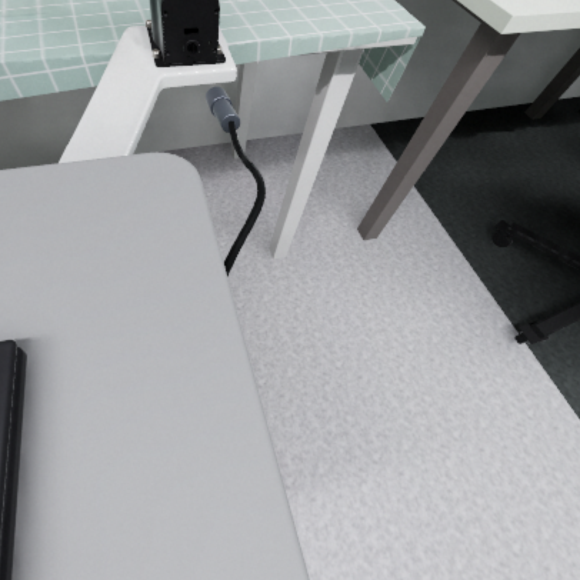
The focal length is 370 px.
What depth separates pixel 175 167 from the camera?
0.733ft

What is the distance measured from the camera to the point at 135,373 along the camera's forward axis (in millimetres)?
167

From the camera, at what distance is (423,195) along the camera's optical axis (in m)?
1.436

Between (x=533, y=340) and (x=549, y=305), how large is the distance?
0.228 m

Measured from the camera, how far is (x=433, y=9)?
118.6 centimetres

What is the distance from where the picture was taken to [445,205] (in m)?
1.434

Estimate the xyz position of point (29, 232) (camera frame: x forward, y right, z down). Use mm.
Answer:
(181, -149, -34)

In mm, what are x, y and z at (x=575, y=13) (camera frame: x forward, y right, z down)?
(655, 458, -476)

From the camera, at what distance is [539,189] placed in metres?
1.574

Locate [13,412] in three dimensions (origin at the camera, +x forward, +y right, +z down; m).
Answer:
(0.139, -0.112, 0.047)

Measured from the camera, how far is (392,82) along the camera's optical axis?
641 millimetres

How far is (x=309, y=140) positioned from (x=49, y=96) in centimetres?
82.1

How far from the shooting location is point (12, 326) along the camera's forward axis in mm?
160

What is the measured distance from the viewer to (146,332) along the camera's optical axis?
175 millimetres
